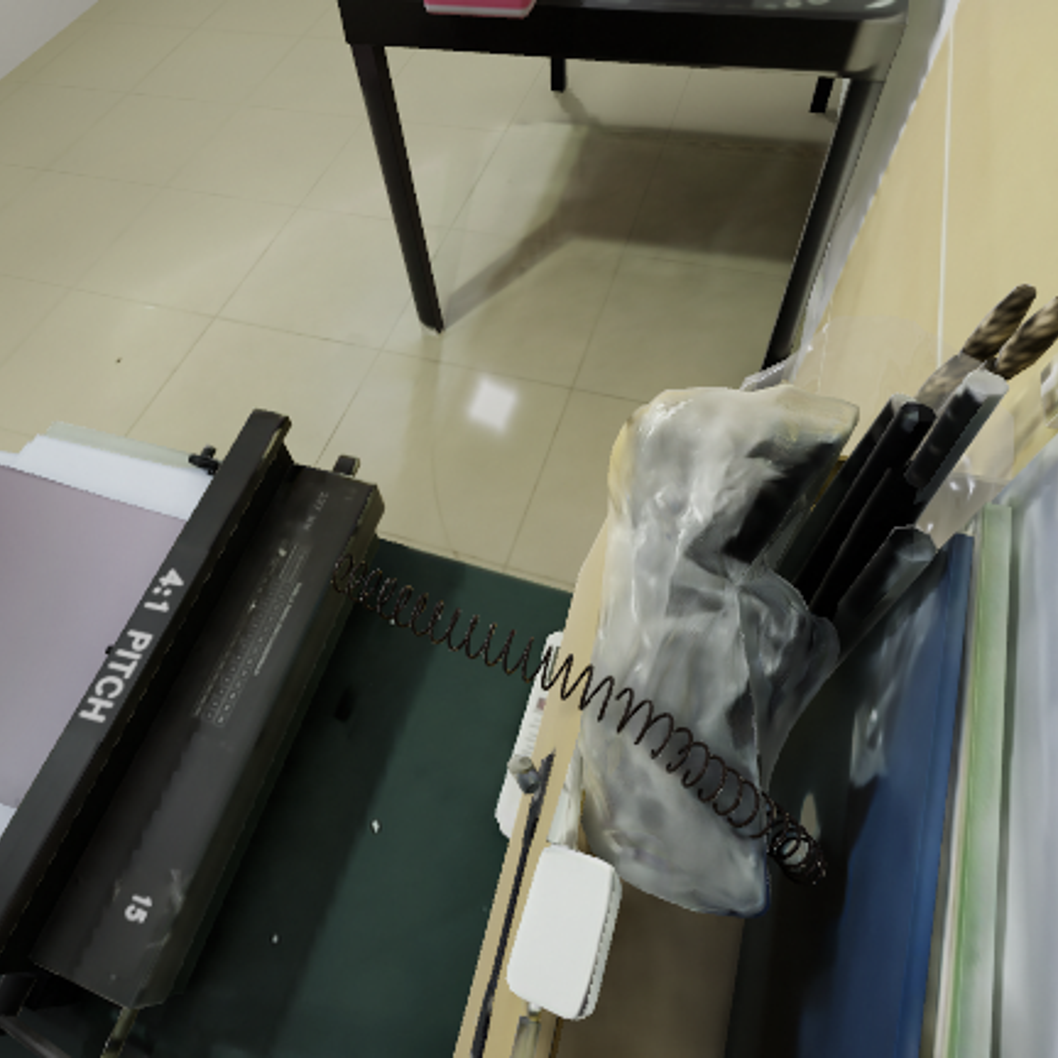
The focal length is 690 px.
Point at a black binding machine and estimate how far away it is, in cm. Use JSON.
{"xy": [160, 841], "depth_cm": 41.5}
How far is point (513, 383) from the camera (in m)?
1.666
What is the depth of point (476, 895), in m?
0.462
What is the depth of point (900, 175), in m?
0.898
